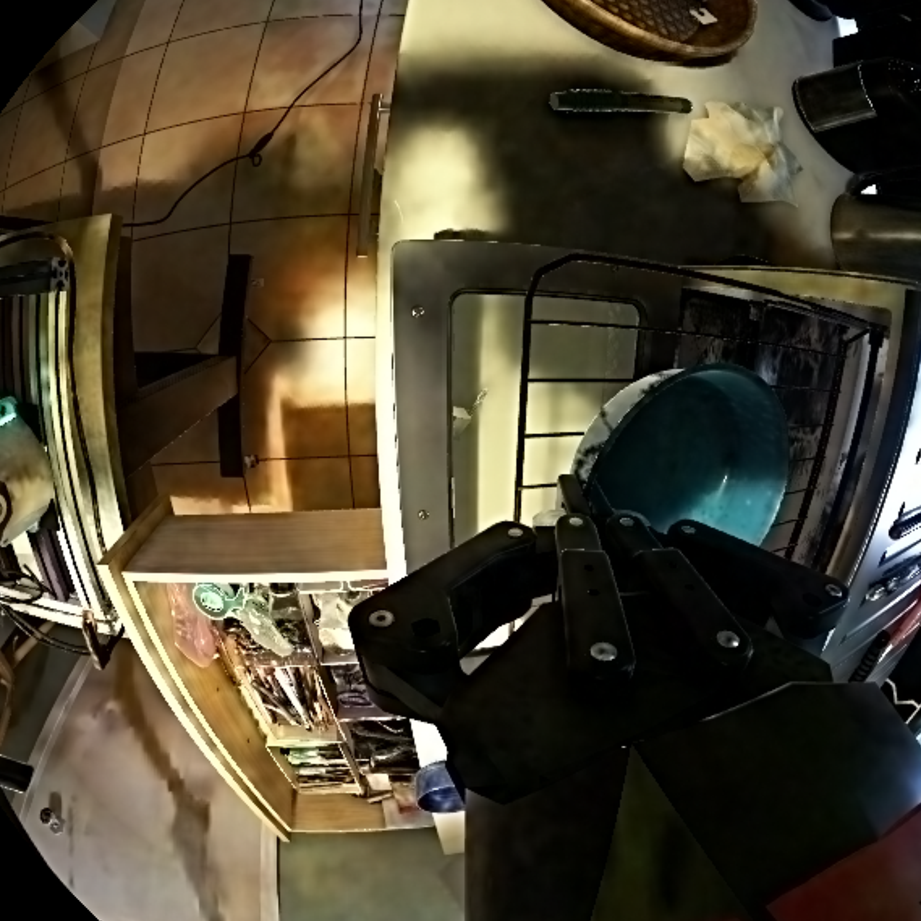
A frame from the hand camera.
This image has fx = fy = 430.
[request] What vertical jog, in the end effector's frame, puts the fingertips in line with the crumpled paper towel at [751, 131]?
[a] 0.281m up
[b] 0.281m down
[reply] [a]
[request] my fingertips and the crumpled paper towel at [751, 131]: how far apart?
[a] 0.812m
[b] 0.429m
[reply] [b]
